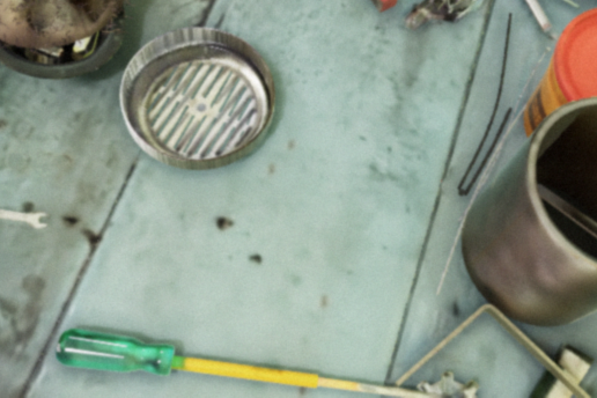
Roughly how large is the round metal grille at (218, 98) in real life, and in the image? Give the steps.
Real size ≈ 11.9 cm
Opposite edges: (120, 98), (275, 98)
Apparent size = 275 - 120 = 155 px
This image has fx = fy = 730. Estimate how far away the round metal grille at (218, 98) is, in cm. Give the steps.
Distance from the camera = focal length × real size / apparent size = 730 × 11.9 / 155 = 56.0 cm
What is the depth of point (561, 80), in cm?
51.5
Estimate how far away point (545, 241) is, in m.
0.429
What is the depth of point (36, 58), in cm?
55.9
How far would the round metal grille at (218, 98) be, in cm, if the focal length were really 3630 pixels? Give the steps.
Distance from the camera = focal length × real size / apparent size = 3630 × 11.9 / 155 = 278.7 cm
